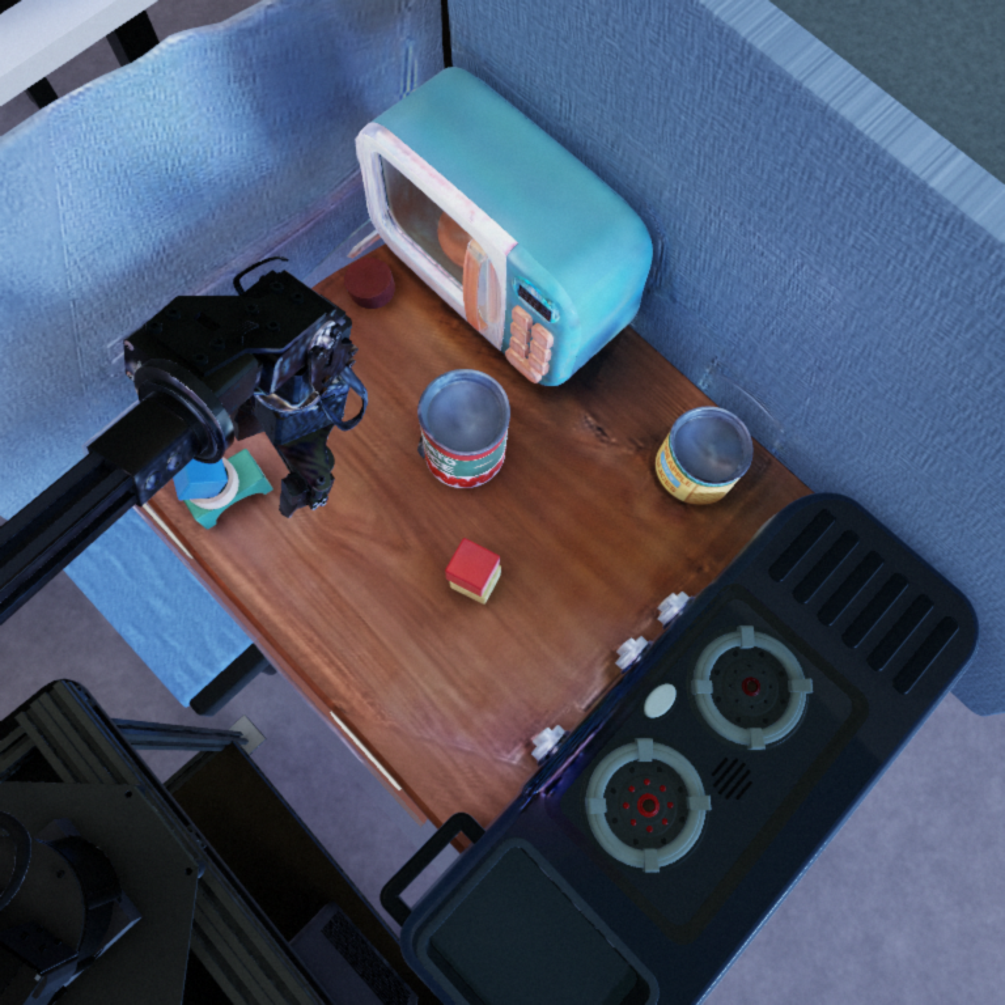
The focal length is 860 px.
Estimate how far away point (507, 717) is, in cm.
65.2
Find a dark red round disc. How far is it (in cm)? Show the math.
Location: (363, 280)
Endpoints: (360, 259), (379, 307)
Apparent span = sqrt((379 - 360)^2 + (307 - 259)^2) = 52 px
Physical span ≈ 4.6 cm
Depth = focal length * physical span / apparent span = 860 * 4.6 / 52 = 76.1 cm
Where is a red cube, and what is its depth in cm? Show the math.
Location: (463, 563)
Endpoints: (452, 557), (491, 576)
Apparent span = sqrt((491 - 452)^2 + (576 - 557)^2) = 43 px
Physical span ≈ 3.2 cm
Depth = focal length * physical span / apparent span = 860 * 3.2 / 43 = 64.0 cm
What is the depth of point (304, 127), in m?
0.805
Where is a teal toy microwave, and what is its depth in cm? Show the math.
Location: (564, 245)
Endpoints: (386, 110), (620, 331)
Apparent span = sqrt((620 - 386)^2 + (331 - 110)^2) = 322 px
Physical span ≈ 23.7 cm
Depth = focal length * physical span / apparent span = 860 * 23.7 / 322 = 63.3 cm
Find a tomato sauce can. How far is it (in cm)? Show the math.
Location: (461, 446)
Endpoints: (421, 428), (507, 428)
Apparent span = 507 - 421 = 86 px
Physical span ≈ 6.3 cm
Depth = focal length * physical span / apparent span = 860 * 6.3 / 86 = 63.0 cm
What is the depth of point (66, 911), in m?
0.498
